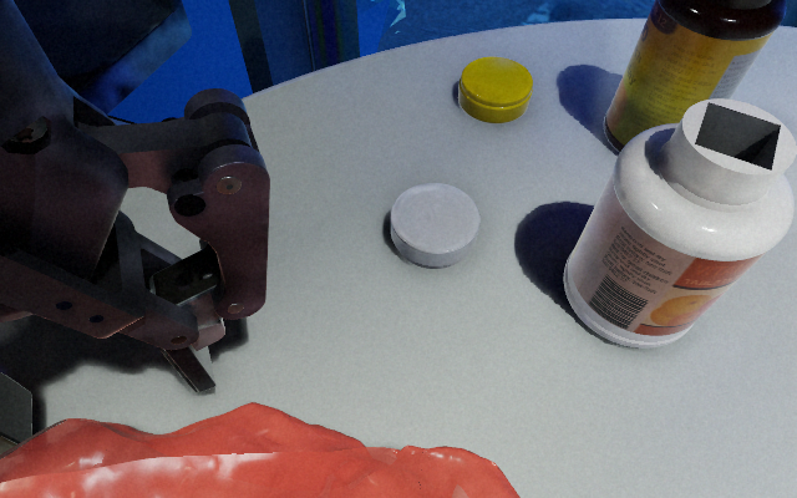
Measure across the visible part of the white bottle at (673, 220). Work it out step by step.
Physical size ≈ 9.6 cm
Opposite edges: (577, 314), (778, 119)
Apparent size = √((778 - 577)² + (314 - 119)²) = 280 px
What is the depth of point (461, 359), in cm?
21.6
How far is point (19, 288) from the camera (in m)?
0.109
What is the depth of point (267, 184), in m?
0.119
